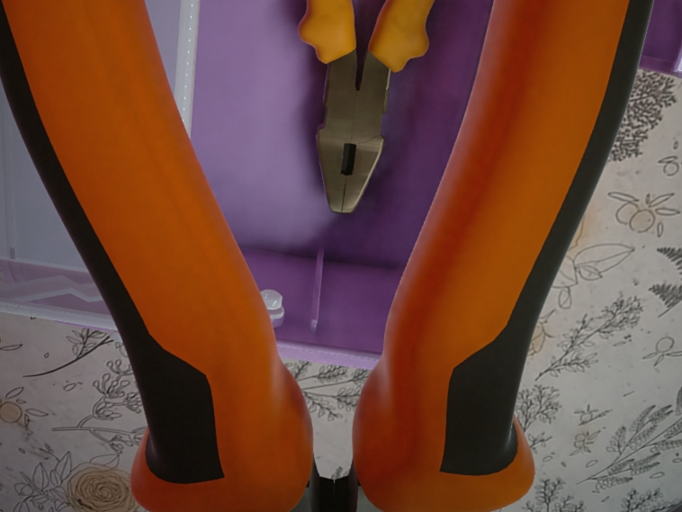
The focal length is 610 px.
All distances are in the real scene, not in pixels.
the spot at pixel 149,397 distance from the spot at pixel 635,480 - 13.0 inches
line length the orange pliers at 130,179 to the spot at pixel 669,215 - 10.4 inches
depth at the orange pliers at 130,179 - 2.1 inches
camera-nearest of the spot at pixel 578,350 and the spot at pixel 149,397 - The spot at pixel 149,397
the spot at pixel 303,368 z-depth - 11.5 inches
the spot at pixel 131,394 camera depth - 11.7 inches
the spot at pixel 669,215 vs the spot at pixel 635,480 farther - The spot at pixel 635,480
